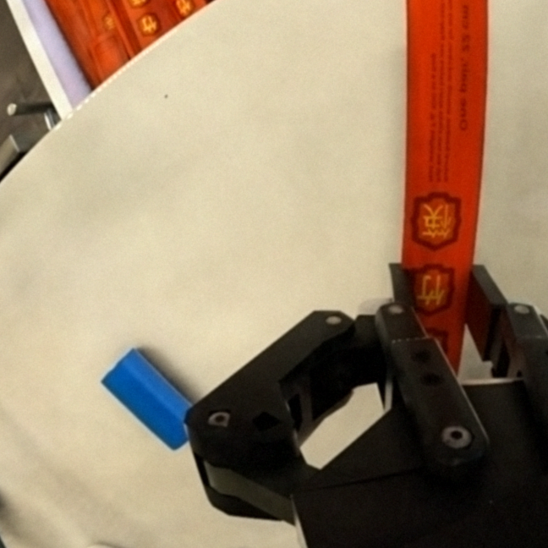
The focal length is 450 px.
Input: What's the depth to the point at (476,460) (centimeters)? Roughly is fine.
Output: 7 cm
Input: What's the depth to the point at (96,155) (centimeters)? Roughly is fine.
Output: 23 cm
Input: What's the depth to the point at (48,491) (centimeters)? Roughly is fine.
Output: 34 cm
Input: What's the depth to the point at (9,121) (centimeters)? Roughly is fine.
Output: 117 cm
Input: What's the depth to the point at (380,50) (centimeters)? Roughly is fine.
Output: 19 cm
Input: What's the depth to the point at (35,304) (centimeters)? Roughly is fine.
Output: 27 cm
